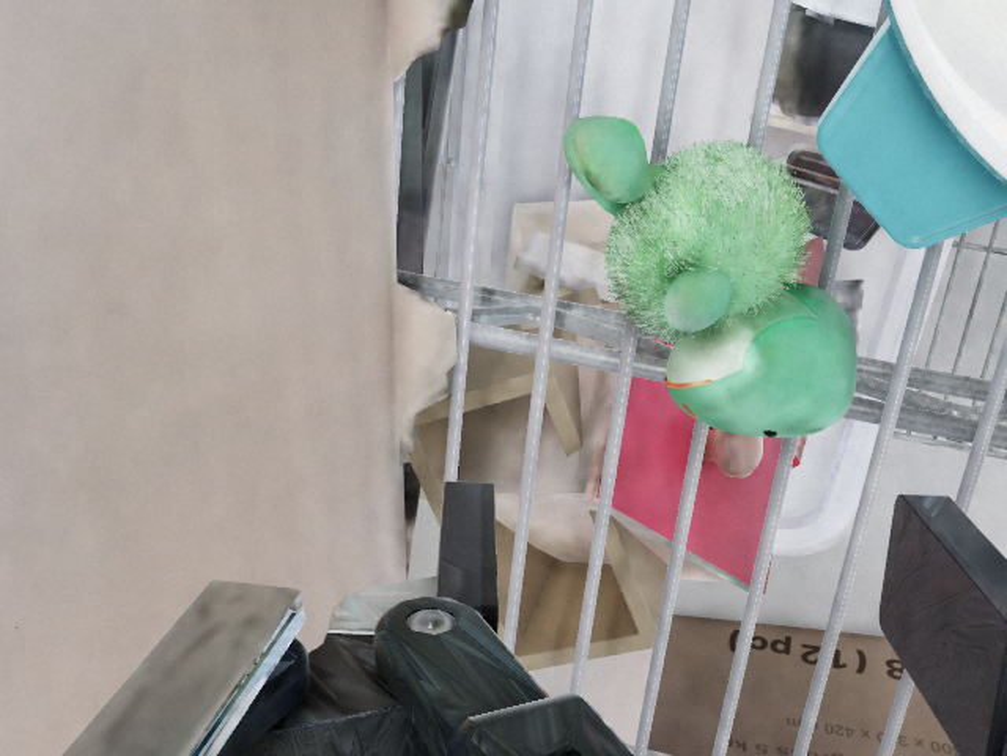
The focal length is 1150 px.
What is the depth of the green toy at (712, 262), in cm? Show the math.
True span: about 6.1 cm
Opposite edges: (673, 153), (775, 437)
Span in the image = sqrt((775 - 673)^2 + (437 - 153)^2) = 302 px
Distance = focal length * true span / span in the image = 1150 * 6.1 / 302 = 23.2 cm
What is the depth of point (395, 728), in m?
0.12
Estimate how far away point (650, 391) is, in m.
0.45
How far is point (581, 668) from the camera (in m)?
0.30
